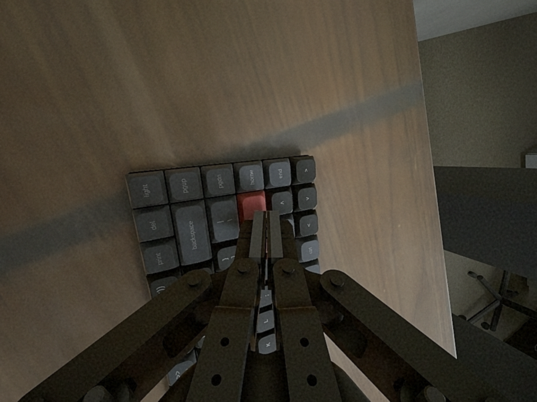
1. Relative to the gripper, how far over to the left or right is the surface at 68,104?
left 10.3 centimeters
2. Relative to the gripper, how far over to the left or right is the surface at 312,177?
right 3.1 centimeters
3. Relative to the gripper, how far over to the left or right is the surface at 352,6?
right 6.1 centimeters
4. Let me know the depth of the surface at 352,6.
16.9 centimeters
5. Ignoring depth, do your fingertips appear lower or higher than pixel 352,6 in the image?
lower
